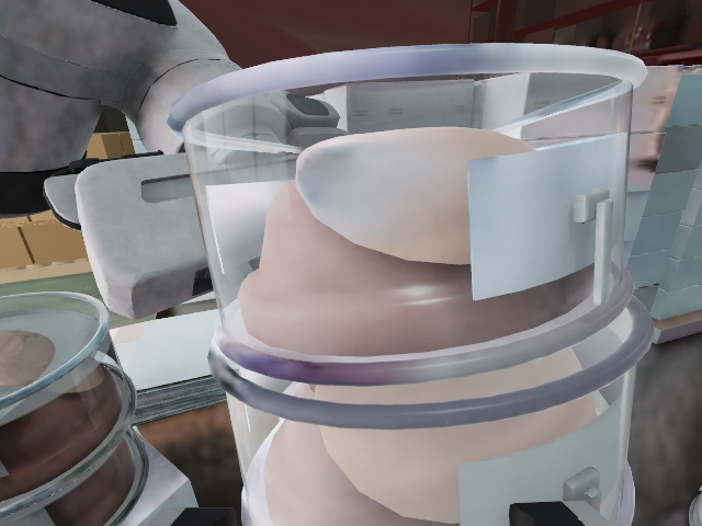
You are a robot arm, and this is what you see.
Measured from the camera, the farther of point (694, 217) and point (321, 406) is point (694, 217).
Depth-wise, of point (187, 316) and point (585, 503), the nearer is point (585, 503).
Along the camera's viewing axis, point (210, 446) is 496 millimetres out.
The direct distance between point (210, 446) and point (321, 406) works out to 526 millimetres.
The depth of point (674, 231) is 580 millimetres.
